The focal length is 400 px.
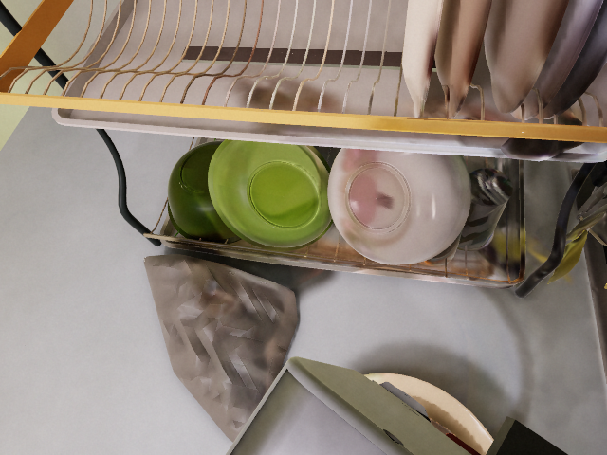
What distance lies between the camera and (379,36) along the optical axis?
0.393 metres

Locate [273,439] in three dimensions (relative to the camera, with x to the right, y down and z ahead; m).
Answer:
(-0.007, 0.051, 0.094)

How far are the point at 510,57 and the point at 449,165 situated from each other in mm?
155

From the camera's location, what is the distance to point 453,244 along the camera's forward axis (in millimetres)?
464

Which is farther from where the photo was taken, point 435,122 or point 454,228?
point 454,228

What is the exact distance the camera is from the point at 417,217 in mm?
395

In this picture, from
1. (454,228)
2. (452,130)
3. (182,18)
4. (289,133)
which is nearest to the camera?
(452,130)

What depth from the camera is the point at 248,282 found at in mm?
523

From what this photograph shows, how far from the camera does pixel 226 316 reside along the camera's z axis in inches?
19.77

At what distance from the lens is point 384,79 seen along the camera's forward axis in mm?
365

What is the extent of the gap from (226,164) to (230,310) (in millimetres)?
185

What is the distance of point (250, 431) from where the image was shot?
0.100 m

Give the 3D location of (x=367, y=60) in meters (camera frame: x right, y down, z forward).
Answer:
(0.062, -0.161, 0.381)

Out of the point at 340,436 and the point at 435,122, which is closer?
the point at 340,436

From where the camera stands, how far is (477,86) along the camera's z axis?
27.9 cm

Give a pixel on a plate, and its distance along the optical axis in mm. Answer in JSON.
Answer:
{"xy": [414, 29], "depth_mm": 252}

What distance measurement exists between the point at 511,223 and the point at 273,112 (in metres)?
0.400

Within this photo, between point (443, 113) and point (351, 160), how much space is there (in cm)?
11.3
